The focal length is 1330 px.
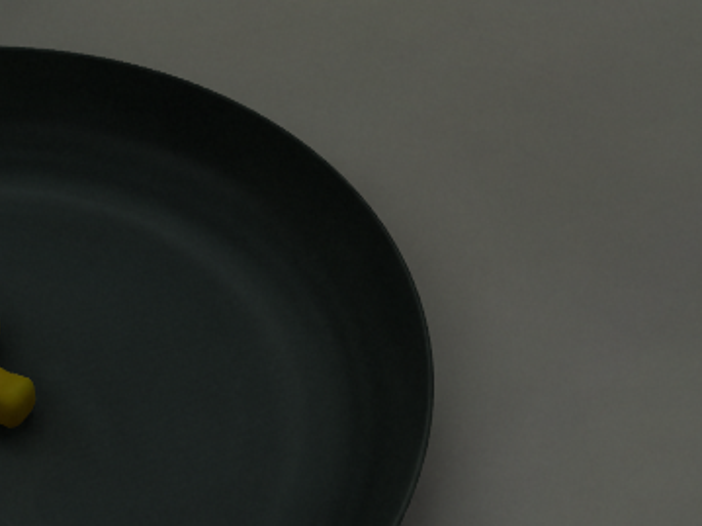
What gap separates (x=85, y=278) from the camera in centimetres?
40.8

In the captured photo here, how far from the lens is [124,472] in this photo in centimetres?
36.0

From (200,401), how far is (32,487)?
2.12 inches

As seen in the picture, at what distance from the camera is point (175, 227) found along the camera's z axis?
427 mm

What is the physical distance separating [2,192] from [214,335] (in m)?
0.090

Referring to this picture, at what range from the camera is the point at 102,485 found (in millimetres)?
356

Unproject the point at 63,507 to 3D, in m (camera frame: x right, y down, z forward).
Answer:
(-0.076, 0.065, 0.350)

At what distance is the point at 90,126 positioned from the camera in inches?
17.34

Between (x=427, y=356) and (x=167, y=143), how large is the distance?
0.426 feet

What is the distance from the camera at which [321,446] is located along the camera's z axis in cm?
37.0

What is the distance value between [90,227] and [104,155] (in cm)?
2.9

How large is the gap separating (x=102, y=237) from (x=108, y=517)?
0.346 ft

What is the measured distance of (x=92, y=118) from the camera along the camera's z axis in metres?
0.440

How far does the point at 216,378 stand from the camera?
1.268ft

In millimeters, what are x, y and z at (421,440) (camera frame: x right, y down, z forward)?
(18, 45, 338)

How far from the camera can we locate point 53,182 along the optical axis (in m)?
0.435

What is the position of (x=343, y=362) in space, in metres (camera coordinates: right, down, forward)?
(-0.002, 0.029, 0.388)

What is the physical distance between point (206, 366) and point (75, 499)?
5.8 centimetres
